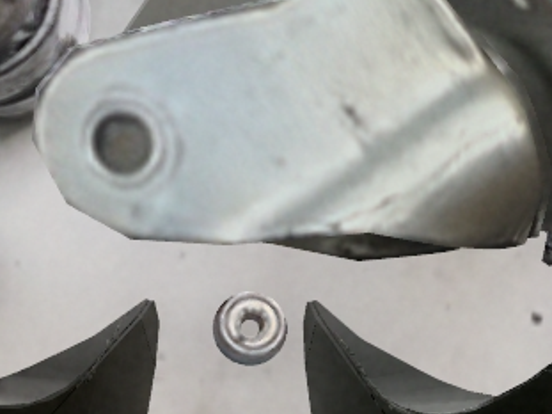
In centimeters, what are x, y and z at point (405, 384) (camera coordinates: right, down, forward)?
(2.1, 2.8, 7.9)

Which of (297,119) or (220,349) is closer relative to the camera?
(297,119)

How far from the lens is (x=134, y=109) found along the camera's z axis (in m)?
0.073

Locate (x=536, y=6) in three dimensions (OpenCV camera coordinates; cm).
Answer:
(5.3, -4.1, 9.5)

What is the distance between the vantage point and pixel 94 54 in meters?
0.073

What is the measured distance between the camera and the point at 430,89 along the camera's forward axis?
0.089m

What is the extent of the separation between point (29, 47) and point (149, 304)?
0.079 meters

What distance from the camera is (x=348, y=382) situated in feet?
0.299

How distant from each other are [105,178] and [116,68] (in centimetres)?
1.6

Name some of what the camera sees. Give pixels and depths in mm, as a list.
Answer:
- small silver bearing (270,317): 150 mm
- large metal bracket (423,41): 89 mm

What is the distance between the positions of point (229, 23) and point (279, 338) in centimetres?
9.6

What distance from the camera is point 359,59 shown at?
84 mm

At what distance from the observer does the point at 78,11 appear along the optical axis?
15.1 centimetres

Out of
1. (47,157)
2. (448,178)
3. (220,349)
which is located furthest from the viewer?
(220,349)

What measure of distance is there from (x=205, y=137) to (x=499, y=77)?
0.058 m

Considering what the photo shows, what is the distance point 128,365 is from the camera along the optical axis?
10.9 cm

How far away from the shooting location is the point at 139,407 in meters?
0.119

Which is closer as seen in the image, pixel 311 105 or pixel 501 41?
pixel 311 105
